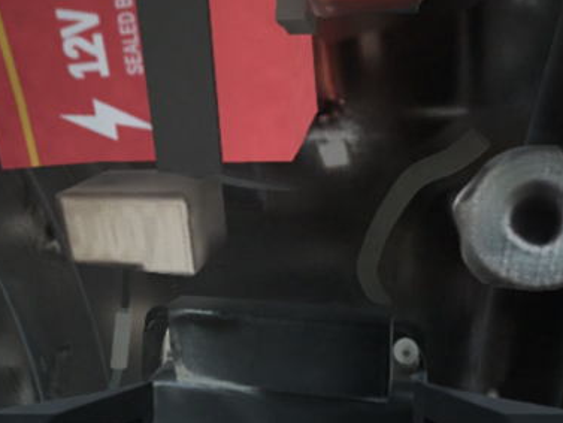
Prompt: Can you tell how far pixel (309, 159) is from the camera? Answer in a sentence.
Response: From the lens, pixel (309, 159) is about 22.2 cm away.

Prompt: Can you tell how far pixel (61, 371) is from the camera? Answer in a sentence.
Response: From the lens, pixel (61, 371) is about 23.2 cm away.

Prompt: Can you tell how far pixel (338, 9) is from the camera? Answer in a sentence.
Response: From the lens, pixel (338, 9) is about 13.0 cm away.

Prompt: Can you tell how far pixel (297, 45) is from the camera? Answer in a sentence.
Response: From the lens, pixel (297, 45) is about 15.6 cm away.

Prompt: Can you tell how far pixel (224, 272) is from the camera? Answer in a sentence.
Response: From the lens, pixel (224, 272) is about 27.3 cm away.

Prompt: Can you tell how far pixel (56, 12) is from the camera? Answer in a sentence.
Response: From the lens, pixel (56, 12) is about 15.3 cm away.

